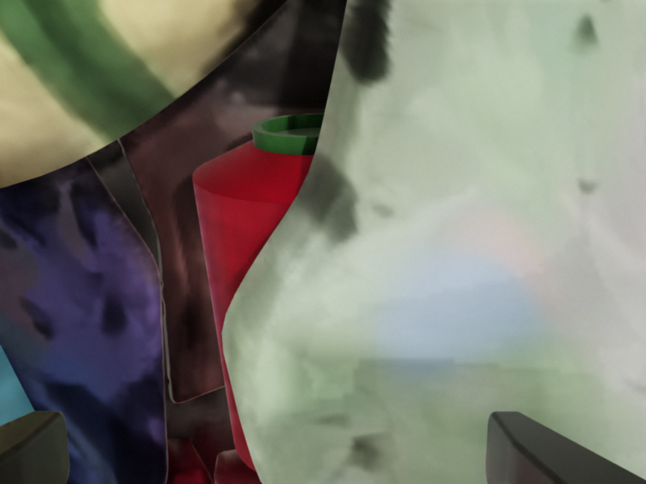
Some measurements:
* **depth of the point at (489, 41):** 17 centimeters.
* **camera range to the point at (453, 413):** 17 centimeters.
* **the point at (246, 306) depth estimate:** 19 centimeters.
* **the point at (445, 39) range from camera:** 17 centimeters.
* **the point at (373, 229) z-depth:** 17 centimeters.
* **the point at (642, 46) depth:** 17 centimeters.
